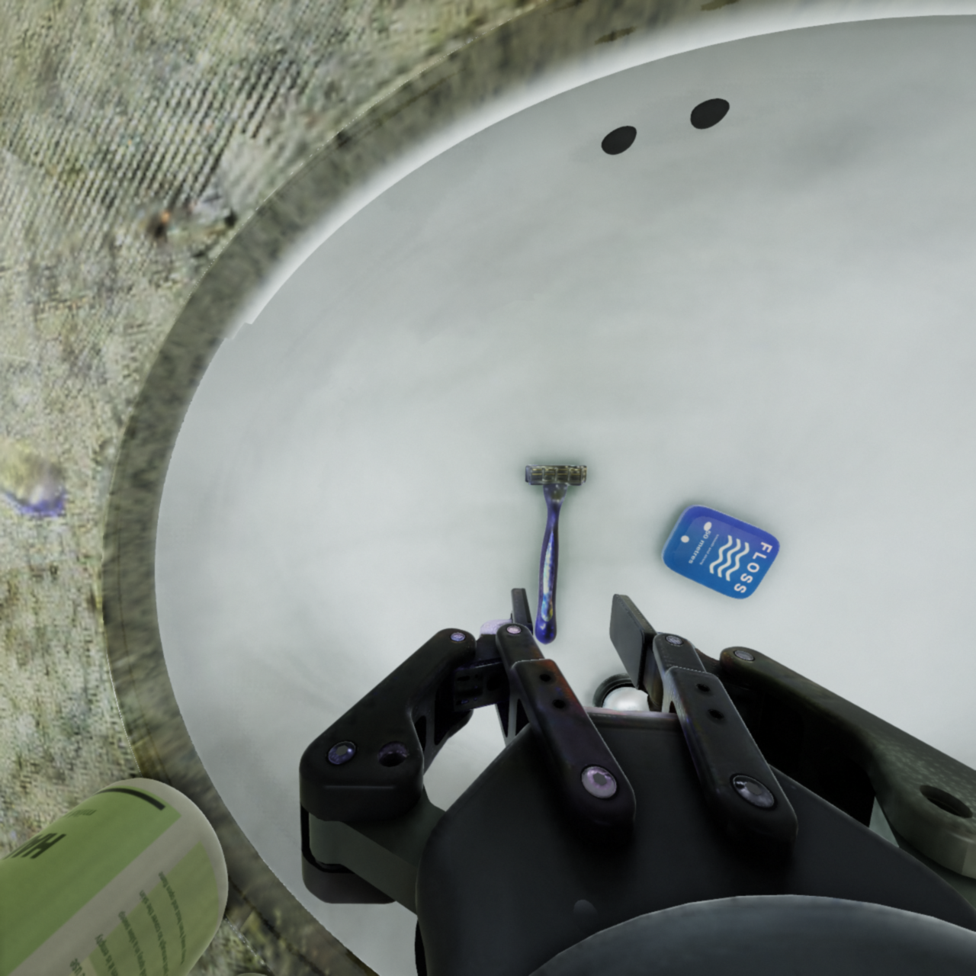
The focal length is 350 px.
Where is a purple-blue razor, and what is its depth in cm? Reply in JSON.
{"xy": [557, 490], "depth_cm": 21.9}
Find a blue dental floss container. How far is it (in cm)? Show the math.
Location: (731, 544)
Opposite edges: (704, 585), (735, 517)
Size in pixels = sqrt((735 - 704)^2 + (585 - 517)^2) = 75 px
True size ≈ 4.4 cm
Depth = focal length * true size / size in pixels = 350 * 4.4 / 75 = 20.5 cm
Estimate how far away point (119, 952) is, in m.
0.094
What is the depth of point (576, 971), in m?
0.030
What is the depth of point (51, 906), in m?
0.092
